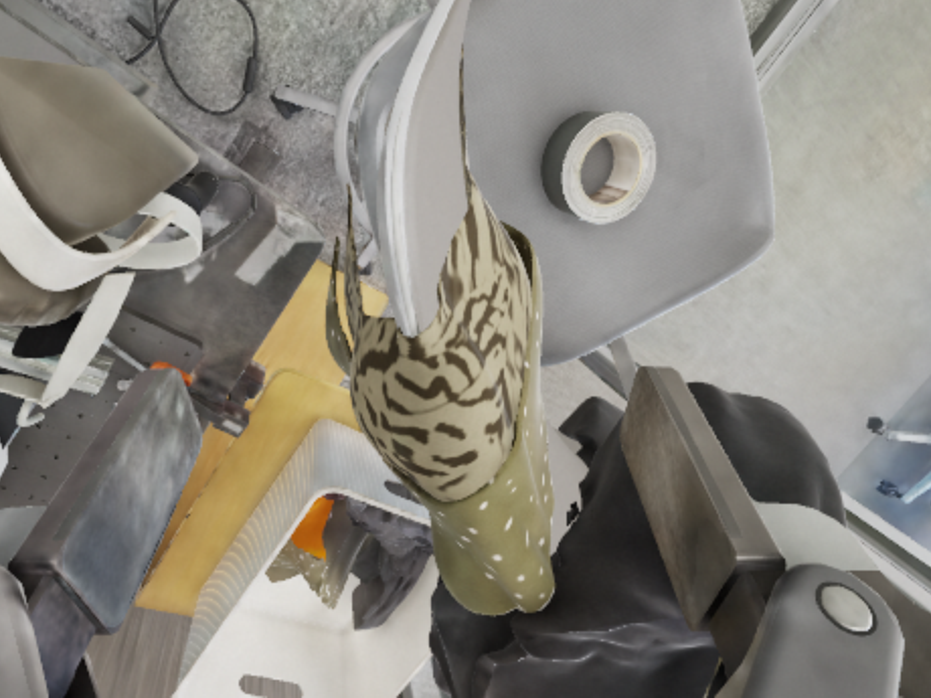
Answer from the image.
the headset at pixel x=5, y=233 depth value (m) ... 0.257
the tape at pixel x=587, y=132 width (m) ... 0.132
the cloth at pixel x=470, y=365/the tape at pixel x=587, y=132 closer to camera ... cloth
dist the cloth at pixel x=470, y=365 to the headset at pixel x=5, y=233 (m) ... 0.241
